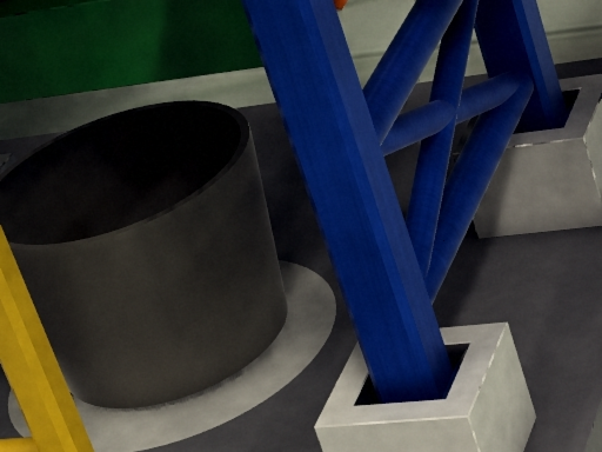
Please give distance of pixel <66, 360> from the trestle @ <400, 341>. Roughly is fine. 10 cm
How far does the trestle @ <400, 341> lie from the point of view of this shot? Roughly is fine. 39 cm
Kindly provide the distance between pixel <423, 167> and pixel <582, 323>. Roughly is fine. 5 cm
Say the depth of pixel <582, 323>. Roughly is fine. 44 cm
